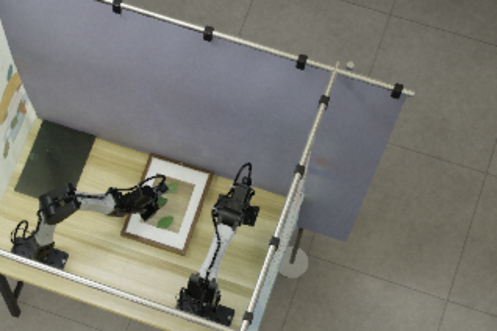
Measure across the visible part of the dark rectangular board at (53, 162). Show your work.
Real size: about 20.3 cm
Opposite edges: (30, 153), (80, 173)
Size in pixels = sqrt((80 - 30)^2 + (173 - 153)^2) = 54 px
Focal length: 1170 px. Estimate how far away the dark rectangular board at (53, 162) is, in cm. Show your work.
Depth = focal length * real size / size in pixels = 1170 * 20.3 / 54 = 439.8 cm
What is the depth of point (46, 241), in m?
3.960
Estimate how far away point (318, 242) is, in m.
4.894
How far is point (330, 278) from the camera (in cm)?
484.5
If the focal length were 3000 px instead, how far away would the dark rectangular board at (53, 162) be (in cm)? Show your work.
Depth = focal length * real size / size in pixels = 3000 * 20.3 / 54 = 1127.8 cm
